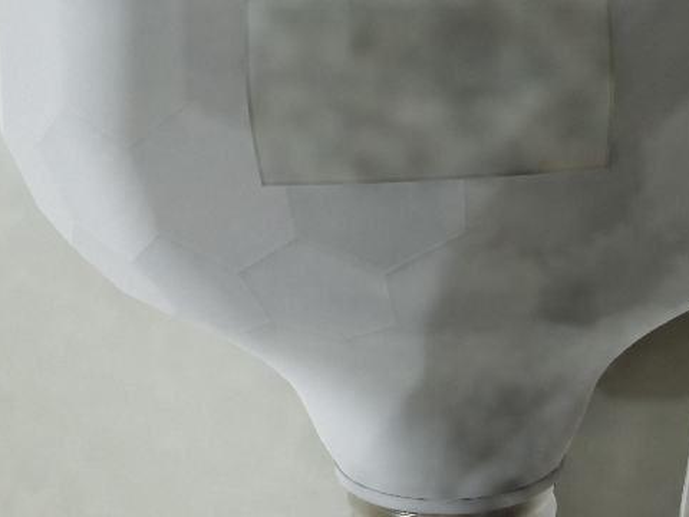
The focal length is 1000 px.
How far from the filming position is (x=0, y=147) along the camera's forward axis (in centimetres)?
18.4

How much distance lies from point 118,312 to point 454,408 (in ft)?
0.300

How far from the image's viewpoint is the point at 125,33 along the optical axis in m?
0.076

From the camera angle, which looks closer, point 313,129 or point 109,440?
point 313,129

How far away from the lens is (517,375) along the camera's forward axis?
9.7cm

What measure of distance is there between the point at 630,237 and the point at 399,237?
1.8 centimetres

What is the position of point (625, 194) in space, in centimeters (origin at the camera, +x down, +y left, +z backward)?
(-0.5, -2.1, -7.3)

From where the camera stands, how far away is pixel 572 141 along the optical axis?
7.0 cm

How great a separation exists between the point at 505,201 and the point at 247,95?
0.020 meters

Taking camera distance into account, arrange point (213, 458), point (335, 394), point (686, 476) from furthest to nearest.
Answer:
point (213, 458) → point (686, 476) → point (335, 394)

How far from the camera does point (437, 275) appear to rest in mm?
77

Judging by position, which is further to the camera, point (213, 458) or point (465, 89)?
point (213, 458)

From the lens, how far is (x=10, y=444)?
183 mm

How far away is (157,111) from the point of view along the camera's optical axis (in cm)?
7.5

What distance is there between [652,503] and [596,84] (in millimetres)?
102

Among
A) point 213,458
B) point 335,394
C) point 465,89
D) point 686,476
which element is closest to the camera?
point 465,89

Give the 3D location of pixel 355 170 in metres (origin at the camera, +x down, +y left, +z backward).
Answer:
(-0.006, -0.001, -0.071)

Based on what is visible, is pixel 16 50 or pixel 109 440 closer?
pixel 16 50

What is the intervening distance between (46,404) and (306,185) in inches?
4.85

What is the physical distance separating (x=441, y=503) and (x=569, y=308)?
3.8 centimetres

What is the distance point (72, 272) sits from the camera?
18.0 centimetres

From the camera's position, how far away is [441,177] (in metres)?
0.070

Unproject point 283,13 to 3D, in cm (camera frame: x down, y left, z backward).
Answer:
(-1.7, 0.4, -7.0)
